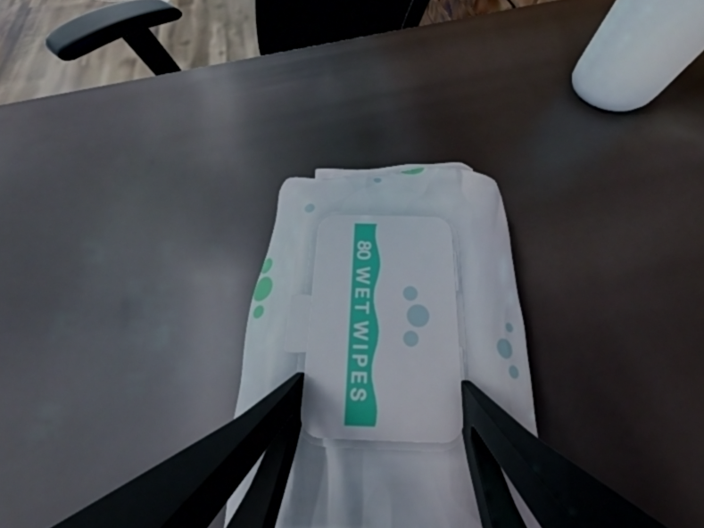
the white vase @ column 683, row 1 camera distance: 12.9 centimetres
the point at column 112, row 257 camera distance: 18.9 centimetres
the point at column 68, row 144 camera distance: 23.5 centimetres
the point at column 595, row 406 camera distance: 12.3 centimetres
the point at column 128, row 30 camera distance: 54.6 centimetres
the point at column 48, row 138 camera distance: 24.0 centimetres
